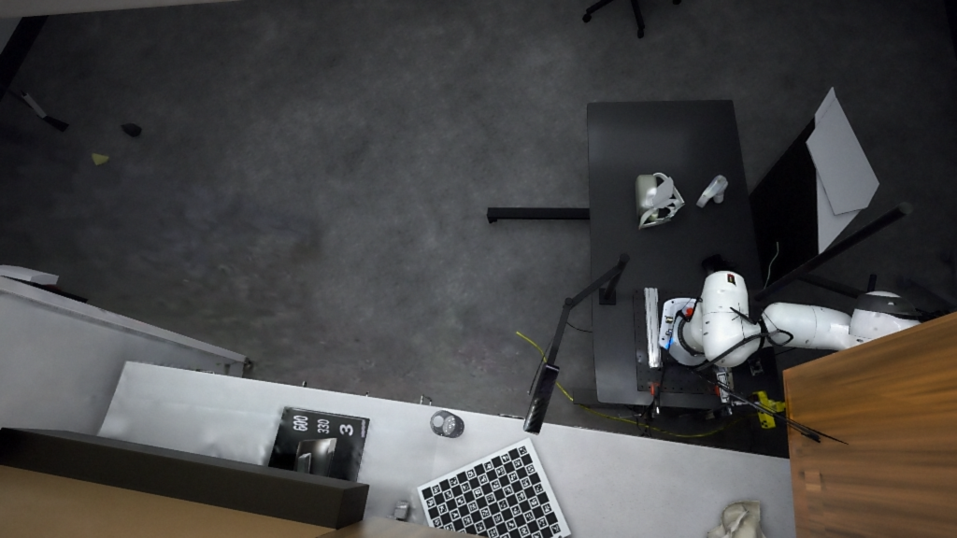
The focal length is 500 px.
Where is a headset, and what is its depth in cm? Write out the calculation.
Location: (651, 197)
Opposite edges: (636, 203), (681, 197)
Apparent size = √((681 − 636)² + (203 − 197)²) = 45 px
True size ≈ 17.5 cm
Depth = focal length × true size ÷ apparent size = 500 × 17.5 ÷ 45 = 194.4 cm
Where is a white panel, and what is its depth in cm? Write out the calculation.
Location: (845, 175)
Opposite edges: (818, 122), (861, 209)
Apparent size = √((861 − 818)² + (209 − 122)²) = 97 px
True size ≈ 39.7 cm
Depth = focal length × true size ÷ apparent size = 500 × 39.7 ÷ 97 = 204.6 cm
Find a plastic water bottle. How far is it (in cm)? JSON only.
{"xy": [454, 425], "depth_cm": 144.4}
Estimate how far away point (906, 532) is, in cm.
73.0
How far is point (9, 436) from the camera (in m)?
1.056
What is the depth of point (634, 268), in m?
1.797
